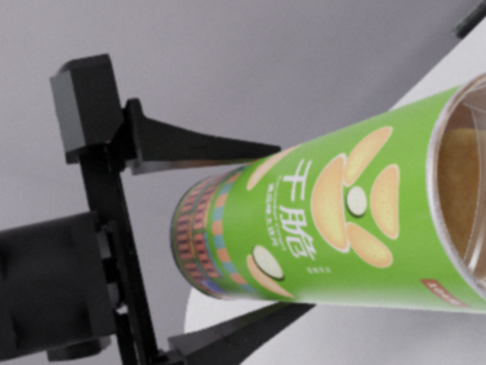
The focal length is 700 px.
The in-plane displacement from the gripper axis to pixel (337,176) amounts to 1.9 inches right and 0.8 inches down.
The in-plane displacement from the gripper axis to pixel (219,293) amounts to 0.9 inches right and 4.6 inches down.
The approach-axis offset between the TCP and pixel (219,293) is 8.4 inches.
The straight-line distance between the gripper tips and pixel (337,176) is 4.8 inches.
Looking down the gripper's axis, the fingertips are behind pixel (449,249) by 2.5 inches.
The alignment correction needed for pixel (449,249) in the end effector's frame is 2.5 inches right and 0.8 inches down.
